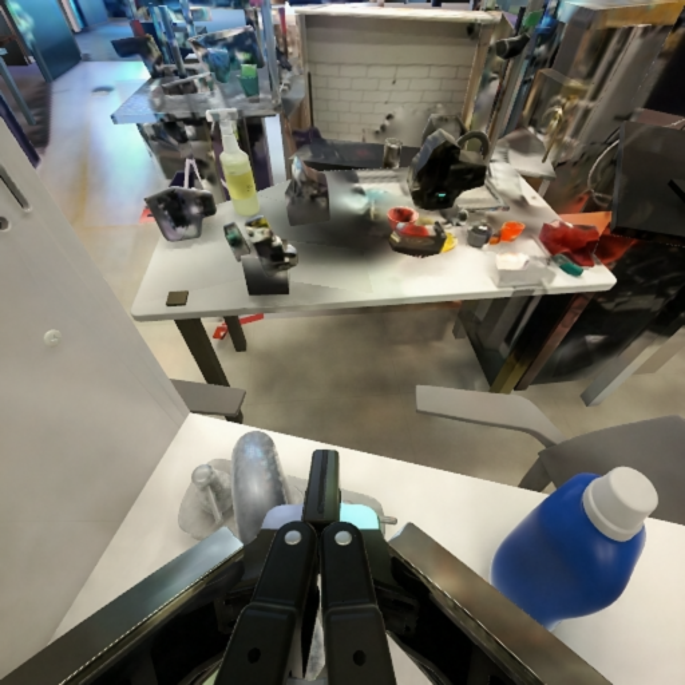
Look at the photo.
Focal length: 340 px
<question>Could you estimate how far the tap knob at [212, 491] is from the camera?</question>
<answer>8.9 in</answer>
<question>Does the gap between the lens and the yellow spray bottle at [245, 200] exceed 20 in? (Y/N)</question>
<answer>Y</answer>
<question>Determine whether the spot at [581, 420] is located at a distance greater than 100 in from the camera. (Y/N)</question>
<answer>N</answer>
